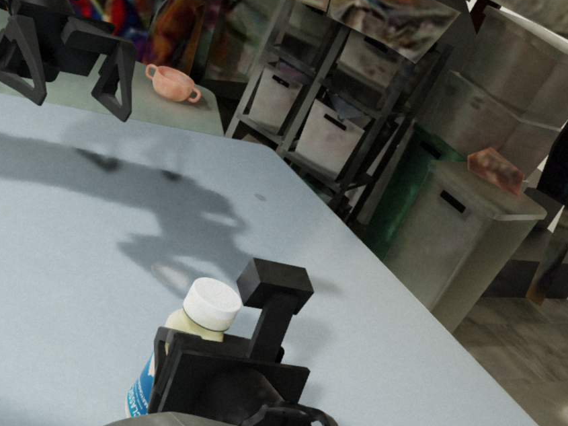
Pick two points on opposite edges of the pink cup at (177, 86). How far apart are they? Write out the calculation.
True span ≈ 15.9 cm
Edge pixels: (145, 73), (200, 95)
Span in the image = √((200 − 145)² + (95 − 73)²) = 59 px
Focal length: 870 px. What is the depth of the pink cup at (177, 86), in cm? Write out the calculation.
Depth = focal length × true span / span in the image = 870 × 15.9 / 59 = 234.5 cm
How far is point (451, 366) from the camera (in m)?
1.078
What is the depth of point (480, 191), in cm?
251.0
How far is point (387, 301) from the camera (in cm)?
115.6
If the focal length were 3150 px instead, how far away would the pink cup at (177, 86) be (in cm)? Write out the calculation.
Depth = focal length × true span / span in the image = 3150 × 15.9 / 59 = 848.9 cm
